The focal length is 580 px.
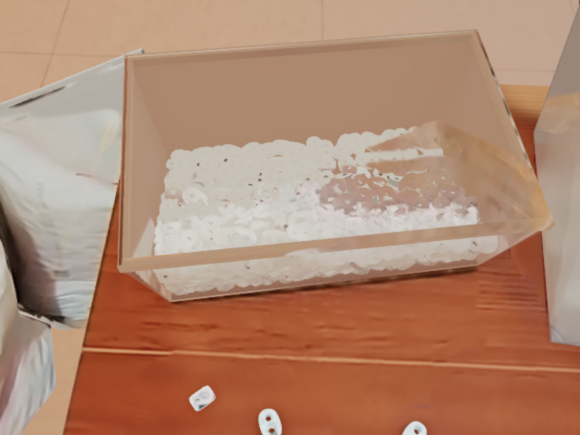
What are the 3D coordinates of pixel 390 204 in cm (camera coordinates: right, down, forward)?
(8.4, -1.1, 48.5)

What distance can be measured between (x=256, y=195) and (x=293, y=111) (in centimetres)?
8.9

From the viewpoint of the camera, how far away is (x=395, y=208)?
48.2cm

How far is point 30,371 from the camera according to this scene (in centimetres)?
83.4

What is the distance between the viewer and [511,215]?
0.44 metres

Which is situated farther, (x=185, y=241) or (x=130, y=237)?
(x=185, y=241)

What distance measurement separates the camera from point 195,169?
524 millimetres

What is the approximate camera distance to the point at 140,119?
467mm

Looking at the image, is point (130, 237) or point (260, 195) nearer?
point (130, 237)

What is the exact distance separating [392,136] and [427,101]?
4.5 centimetres

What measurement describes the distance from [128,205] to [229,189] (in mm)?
114

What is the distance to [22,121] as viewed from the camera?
74.8 centimetres

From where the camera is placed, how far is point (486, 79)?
0.46 m

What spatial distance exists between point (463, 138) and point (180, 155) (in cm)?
25.4

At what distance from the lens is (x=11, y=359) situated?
77.9 cm

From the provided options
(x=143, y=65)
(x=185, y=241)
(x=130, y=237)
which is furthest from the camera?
(x=143, y=65)

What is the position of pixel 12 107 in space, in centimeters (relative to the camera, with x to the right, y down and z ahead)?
(-36.1, -14.3, 74.7)
